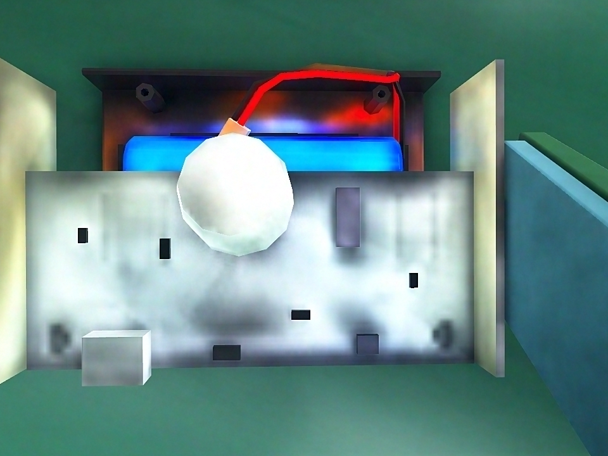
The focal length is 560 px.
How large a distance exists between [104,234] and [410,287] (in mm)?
46

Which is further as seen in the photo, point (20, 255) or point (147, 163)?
point (147, 163)

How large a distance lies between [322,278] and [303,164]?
0.174 feet

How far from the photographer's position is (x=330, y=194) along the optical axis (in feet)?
0.28

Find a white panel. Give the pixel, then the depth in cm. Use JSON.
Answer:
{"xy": [377, 269], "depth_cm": 8.5}

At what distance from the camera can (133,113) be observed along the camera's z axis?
146mm

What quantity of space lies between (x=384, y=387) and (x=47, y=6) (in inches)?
5.46

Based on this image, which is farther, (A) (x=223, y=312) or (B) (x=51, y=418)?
(B) (x=51, y=418)

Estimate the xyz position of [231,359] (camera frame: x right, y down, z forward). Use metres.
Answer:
(-0.011, 0.019, 0.083)

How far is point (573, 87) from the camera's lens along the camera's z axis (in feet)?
0.52

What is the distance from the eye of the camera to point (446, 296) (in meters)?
0.09

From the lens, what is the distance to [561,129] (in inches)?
6.25

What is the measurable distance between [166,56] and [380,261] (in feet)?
0.32

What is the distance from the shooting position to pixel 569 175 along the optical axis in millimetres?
65

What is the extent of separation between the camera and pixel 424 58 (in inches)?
6.17

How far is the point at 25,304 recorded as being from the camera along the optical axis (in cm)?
8.2

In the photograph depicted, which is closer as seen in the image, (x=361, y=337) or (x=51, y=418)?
(x=361, y=337)

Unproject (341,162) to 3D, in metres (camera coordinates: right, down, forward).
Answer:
(0.009, -0.016, 0.133)
